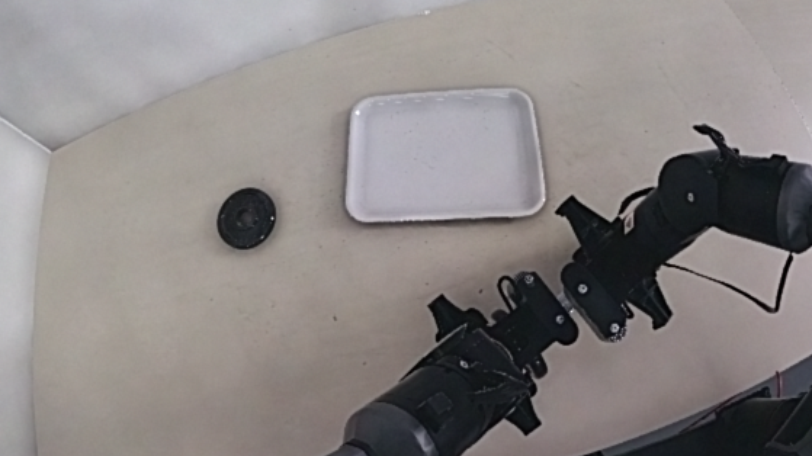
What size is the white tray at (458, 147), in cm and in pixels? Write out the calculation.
Physical size ≈ 26.3 cm
Edges: (348, 158), (540, 151)
Size in pixels = √((540 − 348)² + (158 − 151)²) = 192 px
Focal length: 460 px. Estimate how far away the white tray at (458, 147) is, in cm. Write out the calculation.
Distance = focal length × physical size / size in pixels = 460 × 26.3 / 192 = 63.0 cm
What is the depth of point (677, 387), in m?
0.442
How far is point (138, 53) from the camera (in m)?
0.663
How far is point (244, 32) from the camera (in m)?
0.683
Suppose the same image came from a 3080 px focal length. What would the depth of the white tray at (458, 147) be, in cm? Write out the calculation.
Distance = focal length × physical size / size in pixels = 3080 × 26.3 / 192 = 421.9 cm
